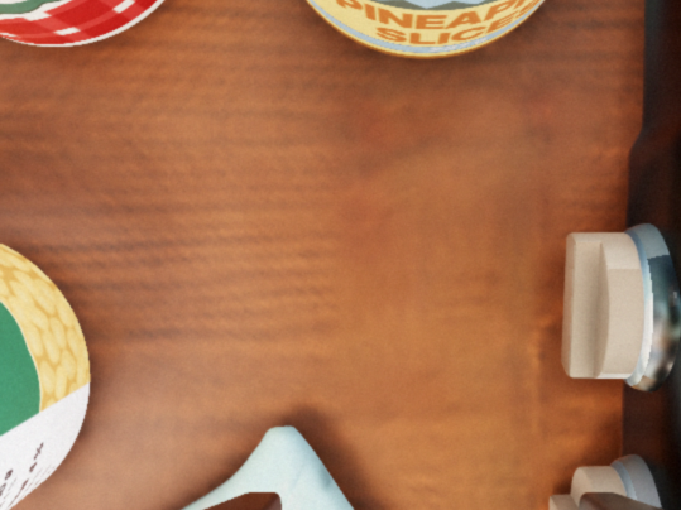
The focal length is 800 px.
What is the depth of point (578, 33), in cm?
17.4
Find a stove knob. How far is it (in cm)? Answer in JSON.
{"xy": [594, 347], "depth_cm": 15.8}
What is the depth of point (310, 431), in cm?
18.1
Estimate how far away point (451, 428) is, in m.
0.18
